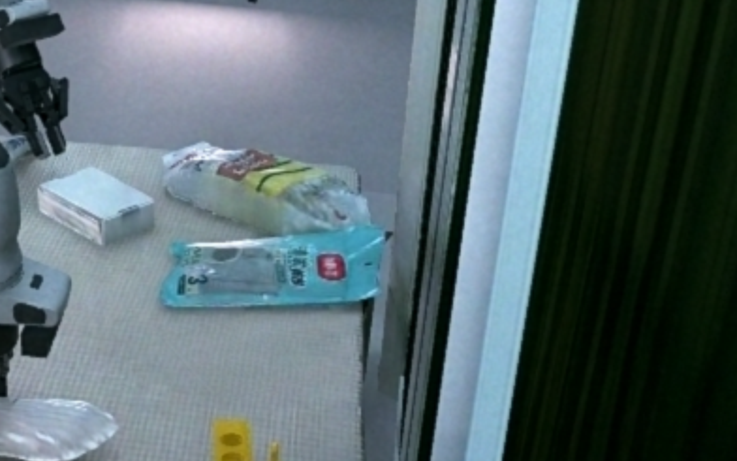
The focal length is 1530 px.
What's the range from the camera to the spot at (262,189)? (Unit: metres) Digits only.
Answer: 2.05
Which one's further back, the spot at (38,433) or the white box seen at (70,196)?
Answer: white box seen at (70,196)
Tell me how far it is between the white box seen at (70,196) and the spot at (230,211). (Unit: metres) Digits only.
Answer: 0.22
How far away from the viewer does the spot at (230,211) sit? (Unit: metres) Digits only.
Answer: 2.09
